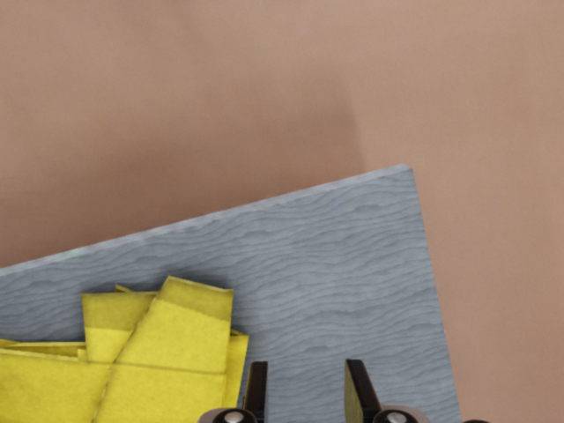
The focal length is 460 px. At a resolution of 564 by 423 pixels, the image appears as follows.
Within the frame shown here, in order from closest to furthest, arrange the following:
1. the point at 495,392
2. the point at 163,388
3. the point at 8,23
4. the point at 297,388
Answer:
the point at 163,388, the point at 297,388, the point at 8,23, the point at 495,392

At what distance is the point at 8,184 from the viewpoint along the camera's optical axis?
1.138ft

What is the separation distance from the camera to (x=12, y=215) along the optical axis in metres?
0.353

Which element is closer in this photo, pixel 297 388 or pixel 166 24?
pixel 297 388

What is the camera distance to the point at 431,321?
0.911ft

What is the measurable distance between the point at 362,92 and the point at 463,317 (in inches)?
7.88

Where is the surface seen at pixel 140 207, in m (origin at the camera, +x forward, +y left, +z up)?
(0.352, 0.108, 0.003)

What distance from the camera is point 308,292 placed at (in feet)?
0.893

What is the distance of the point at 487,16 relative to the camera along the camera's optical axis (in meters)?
0.320

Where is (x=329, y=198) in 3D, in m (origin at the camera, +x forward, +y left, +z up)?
(0.258, -0.026, 0.007)

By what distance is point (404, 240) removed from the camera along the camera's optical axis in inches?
10.42

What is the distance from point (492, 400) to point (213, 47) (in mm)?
368

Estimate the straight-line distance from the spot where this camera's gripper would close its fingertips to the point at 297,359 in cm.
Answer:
12.1

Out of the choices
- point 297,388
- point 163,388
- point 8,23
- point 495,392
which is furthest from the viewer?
point 495,392

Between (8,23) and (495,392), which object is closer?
(8,23)

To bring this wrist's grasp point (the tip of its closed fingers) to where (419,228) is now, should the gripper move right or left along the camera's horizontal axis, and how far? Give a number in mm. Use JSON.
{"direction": "right", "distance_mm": 69}

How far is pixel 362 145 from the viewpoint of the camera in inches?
13.47

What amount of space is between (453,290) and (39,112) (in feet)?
1.127

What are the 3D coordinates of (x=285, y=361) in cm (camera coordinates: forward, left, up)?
(28.4, -0.2, -9.2)

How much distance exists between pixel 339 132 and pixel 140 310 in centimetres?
18.4

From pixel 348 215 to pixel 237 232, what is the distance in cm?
6.4

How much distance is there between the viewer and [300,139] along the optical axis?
1.117ft

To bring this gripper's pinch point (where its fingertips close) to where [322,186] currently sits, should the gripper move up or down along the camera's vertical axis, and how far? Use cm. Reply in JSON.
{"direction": "up", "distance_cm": 7.7}

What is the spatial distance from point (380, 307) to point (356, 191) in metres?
0.072

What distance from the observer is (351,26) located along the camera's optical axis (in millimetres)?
321

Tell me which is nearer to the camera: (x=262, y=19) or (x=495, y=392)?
(x=262, y=19)

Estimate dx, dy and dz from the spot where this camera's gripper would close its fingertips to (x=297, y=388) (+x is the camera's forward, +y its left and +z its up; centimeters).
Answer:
(12.3, -0.1, -4.8)
